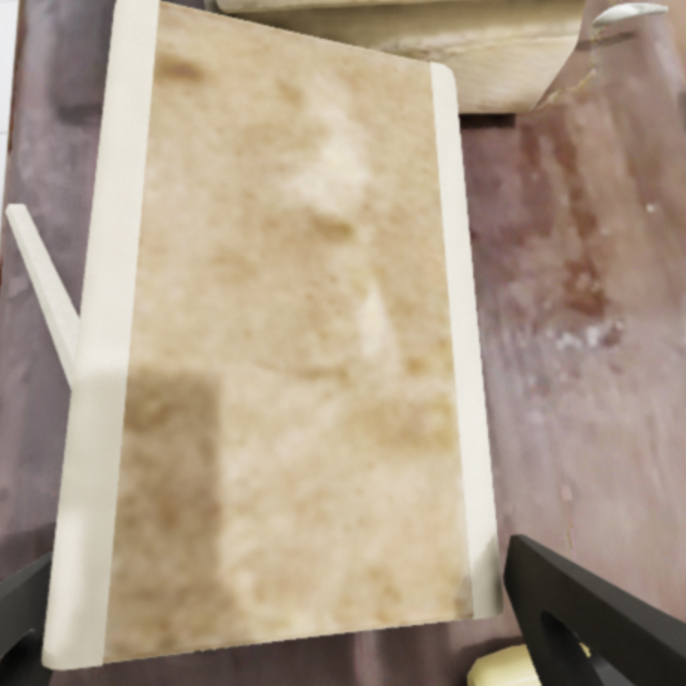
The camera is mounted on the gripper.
Q1. Distance the end effector must still advance to come level with the thin cream strip?
A1. 9.9 cm

Q2. Give the two-axis move, ignoring depth, that centers the gripper on the thin cream strip.
A2. 10.2 cm to the left, 6.6 cm up

